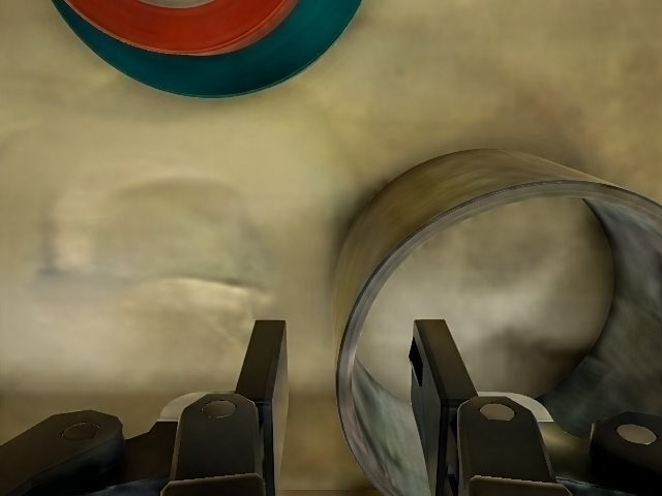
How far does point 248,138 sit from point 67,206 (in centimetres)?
5.1

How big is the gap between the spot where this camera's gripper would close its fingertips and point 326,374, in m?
0.037

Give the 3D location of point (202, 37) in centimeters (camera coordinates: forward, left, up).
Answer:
(11.3, 2.4, 3.8)

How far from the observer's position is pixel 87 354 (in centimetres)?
17.3

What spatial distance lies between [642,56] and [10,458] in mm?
158

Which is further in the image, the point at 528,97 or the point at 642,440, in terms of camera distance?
the point at 528,97

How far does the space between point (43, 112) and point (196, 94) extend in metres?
0.047

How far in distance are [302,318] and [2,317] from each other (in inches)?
3.24

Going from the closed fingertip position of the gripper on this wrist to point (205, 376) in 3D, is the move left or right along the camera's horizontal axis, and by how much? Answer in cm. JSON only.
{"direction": "left", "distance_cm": 3.9}

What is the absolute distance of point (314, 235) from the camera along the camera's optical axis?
16.4 cm

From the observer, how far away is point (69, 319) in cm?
17.0

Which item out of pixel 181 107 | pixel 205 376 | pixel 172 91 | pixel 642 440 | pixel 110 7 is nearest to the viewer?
pixel 642 440

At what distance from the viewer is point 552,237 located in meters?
0.165

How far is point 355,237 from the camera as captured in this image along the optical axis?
0.150 meters

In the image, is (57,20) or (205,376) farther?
(205,376)

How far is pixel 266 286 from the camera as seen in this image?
0.168 metres

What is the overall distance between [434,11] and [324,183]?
0.050m

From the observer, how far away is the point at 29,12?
148 millimetres

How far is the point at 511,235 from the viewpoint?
0.165 meters

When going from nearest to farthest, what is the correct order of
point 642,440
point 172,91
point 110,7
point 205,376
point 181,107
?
point 642,440
point 110,7
point 172,91
point 181,107
point 205,376

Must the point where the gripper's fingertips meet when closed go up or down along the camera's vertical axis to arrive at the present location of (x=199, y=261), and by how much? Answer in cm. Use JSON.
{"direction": "up", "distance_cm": 2.2}

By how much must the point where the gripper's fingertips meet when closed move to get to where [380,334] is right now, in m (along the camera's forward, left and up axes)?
(0.032, -0.010, 0.002)

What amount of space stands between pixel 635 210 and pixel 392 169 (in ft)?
0.204

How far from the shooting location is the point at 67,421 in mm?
91

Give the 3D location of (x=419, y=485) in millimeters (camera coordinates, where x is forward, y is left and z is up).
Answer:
(140, -20, -54)

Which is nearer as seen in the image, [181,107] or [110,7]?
[110,7]

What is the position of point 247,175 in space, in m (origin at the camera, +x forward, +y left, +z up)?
(0.160, 0.021, 0.019)
